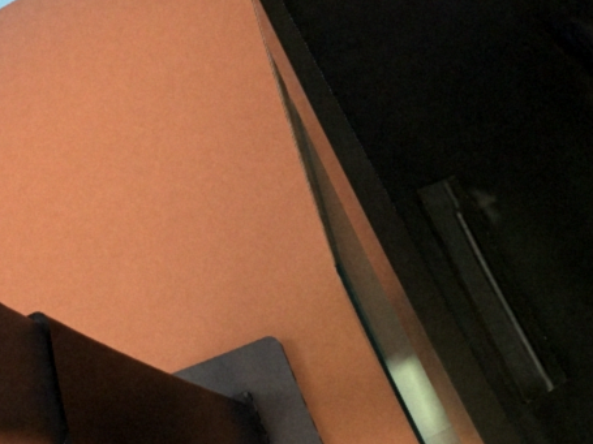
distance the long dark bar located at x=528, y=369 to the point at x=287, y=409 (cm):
98.1
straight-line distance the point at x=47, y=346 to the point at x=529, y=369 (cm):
45.7
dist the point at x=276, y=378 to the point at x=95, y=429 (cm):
72.1
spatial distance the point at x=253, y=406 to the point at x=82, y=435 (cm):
72.6
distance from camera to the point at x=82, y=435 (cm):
44.1
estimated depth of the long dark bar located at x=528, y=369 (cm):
21.9
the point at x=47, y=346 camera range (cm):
46.9
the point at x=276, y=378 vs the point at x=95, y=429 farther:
point at x=276, y=378
